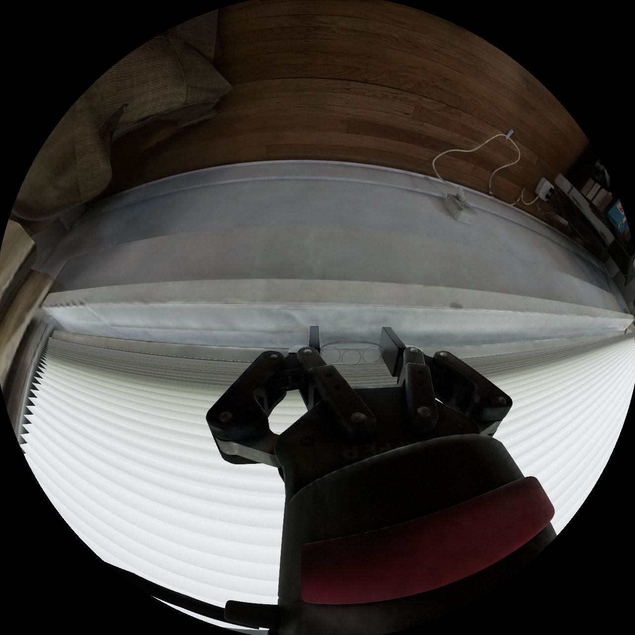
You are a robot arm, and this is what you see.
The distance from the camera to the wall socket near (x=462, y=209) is 50.1 cm.
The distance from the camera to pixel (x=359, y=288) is 16.7 cm.
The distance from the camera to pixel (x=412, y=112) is 49.8 cm.
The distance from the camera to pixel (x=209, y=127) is 53.7 cm.
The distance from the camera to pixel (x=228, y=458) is 7.5 cm.
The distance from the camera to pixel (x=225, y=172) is 64.5 cm.
